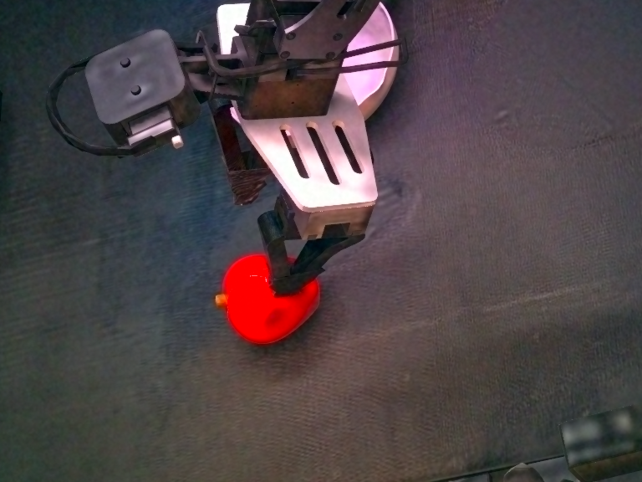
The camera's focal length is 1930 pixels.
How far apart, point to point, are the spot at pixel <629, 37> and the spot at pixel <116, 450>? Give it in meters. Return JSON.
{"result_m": 0.392}

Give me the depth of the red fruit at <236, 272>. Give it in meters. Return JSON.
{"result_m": 1.111}

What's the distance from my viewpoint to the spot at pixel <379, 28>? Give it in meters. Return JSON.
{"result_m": 1.220}

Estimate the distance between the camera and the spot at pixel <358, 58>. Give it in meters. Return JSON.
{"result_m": 1.222}

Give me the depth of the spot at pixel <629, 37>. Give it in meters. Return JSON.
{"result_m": 1.153}

